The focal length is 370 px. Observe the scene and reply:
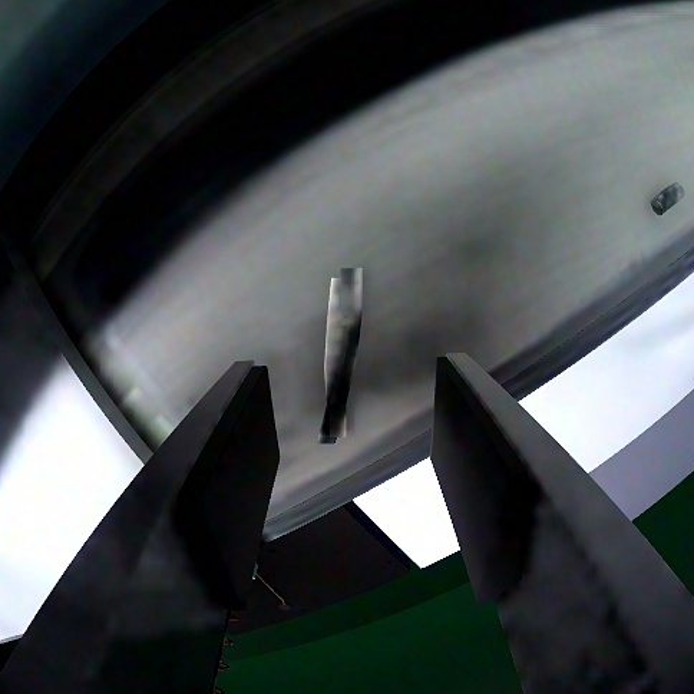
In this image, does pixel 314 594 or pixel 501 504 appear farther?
pixel 314 594

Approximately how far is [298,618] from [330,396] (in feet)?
4.55

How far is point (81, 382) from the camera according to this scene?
0.267 ft

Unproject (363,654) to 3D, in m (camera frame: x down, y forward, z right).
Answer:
(1.287, 1.181, 0.063)

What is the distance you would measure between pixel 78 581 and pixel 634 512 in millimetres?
918

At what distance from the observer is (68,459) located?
0.09m

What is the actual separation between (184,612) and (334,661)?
1.78m

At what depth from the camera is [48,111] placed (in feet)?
0.10

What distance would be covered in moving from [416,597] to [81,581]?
1333 mm

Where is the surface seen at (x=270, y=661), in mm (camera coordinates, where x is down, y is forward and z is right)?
(1395, 1212, -361)

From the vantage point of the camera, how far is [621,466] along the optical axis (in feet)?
1.76

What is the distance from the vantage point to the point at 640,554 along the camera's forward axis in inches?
0.86

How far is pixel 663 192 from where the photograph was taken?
0.235 feet

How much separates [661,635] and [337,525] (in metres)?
0.65

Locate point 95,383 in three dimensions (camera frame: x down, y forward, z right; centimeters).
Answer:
(0.8, 8.6, -7.0)

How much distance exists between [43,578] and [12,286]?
0.14 metres

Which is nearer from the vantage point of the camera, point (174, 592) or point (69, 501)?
point (174, 592)

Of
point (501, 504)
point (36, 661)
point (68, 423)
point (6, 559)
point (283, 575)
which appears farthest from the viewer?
point (283, 575)

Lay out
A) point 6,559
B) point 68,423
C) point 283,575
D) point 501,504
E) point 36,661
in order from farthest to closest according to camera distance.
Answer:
point 283,575, point 6,559, point 68,423, point 501,504, point 36,661

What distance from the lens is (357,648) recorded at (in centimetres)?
116.1

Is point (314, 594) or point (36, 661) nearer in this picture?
point (36, 661)

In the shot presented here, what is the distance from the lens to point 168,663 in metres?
0.02

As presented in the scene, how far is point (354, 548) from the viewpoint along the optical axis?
61.3 cm
